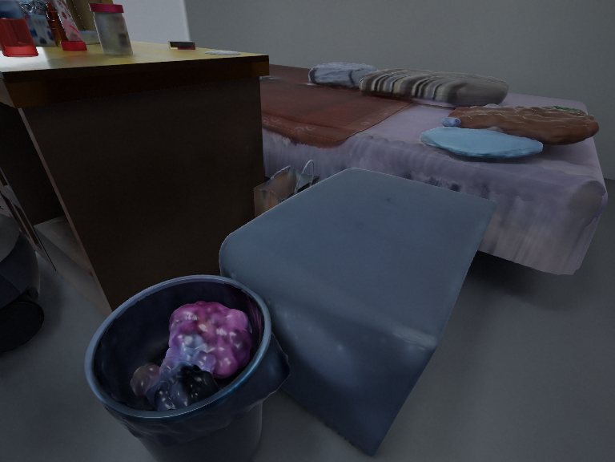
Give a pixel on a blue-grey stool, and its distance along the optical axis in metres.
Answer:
(391, 273), 0.526 metres

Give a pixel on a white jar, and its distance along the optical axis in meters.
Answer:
[115,45], 0.707 meters

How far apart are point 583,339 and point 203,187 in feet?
3.83

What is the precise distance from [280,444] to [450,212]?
2.048 feet

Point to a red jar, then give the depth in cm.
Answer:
(14, 36), 61.4 cm

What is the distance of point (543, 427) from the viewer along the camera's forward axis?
2.272 feet

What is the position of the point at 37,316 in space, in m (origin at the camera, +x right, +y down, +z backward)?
(-0.692, 0.218, -0.801)

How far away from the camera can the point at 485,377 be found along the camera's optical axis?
78.8cm

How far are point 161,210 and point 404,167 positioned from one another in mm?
731

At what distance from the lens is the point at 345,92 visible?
66.46 inches

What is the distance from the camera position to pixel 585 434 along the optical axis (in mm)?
683

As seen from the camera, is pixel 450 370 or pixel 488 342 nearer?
pixel 450 370

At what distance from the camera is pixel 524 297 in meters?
1.03

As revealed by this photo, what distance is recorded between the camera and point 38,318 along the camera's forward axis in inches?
31.76

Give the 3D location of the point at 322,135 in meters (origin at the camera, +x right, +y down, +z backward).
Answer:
(0.054, -0.347, -1.134)

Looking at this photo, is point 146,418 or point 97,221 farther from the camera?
point 97,221

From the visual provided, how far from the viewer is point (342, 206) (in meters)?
0.72

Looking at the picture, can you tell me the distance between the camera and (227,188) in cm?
96.4

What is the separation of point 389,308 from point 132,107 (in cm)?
65.0

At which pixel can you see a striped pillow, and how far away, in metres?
(412, 86), 1.441 metres
